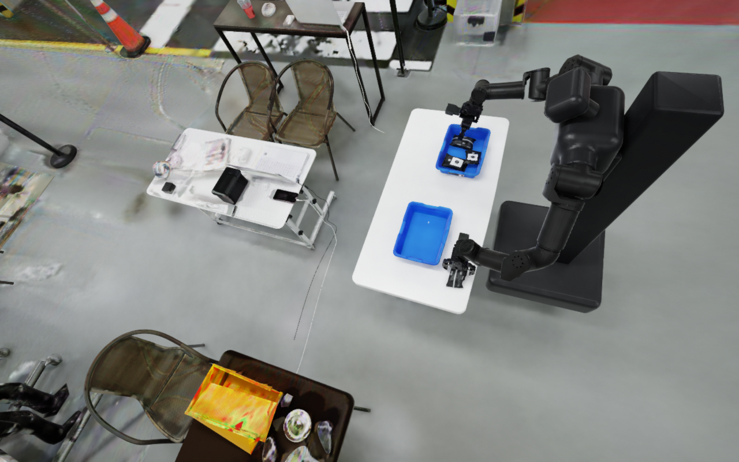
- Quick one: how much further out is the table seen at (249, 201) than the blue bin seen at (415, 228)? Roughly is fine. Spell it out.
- Thirty-eight centimetres
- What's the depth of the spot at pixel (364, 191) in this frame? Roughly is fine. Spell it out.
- Two hundred ninety-six centimetres
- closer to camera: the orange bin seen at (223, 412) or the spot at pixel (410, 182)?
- The orange bin seen at (223, 412)
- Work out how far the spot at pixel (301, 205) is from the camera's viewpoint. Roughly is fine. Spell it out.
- Three hundred three centimetres
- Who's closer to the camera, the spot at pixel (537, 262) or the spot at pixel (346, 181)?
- The spot at pixel (537, 262)
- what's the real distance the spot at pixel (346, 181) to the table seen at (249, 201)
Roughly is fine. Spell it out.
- Ninety-nine centimetres
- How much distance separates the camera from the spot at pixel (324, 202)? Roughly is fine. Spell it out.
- Three hundred centimetres
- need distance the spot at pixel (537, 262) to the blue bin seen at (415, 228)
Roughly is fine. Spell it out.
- Seventy-eight centimetres
